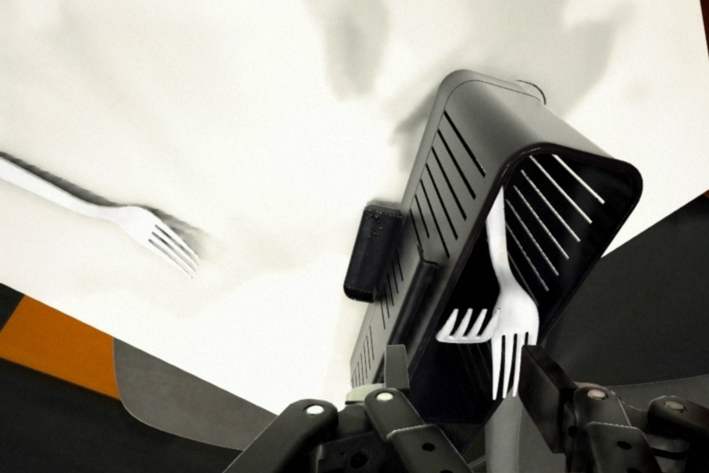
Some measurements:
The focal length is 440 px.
Operator: To aim at the point at column 39, row 61, must I shift up or down in what my camera sees?
Robot: Up
Operator: How much further along its pointing direction must the tool tip go to reach the level of the white fork at column 473, row 337 (centimeters)?
Robot: 2.9cm
Operator: Please report the distance between the lens and the point at column 213, row 64. Answer in centimeters.
Robot: 22.4cm
Operator: How far to the side of the end effector does the white fork at column 473, row 337 lie (centimeters)?
Robot: Right: 1.1cm
Operator: For the TCP to reach the point at column 307, row 139, what translation is needed in the TCP frame (centimeters)?
Robot: Left: 7.2cm, up: 9.1cm, forward: 11.3cm
Operator: How far should the hand move laterally to line up with the point at column 213, row 64 (centimeters)?
Robot: Left: 11.5cm
Operator: Is the point at column 39, row 61 to the gripper's left or to its right?
Robot: Left
Operator: how far ahead of the gripper tips is the point at column 39, row 61 along its axis
Answer in centimeters.
Robot: 8.7cm
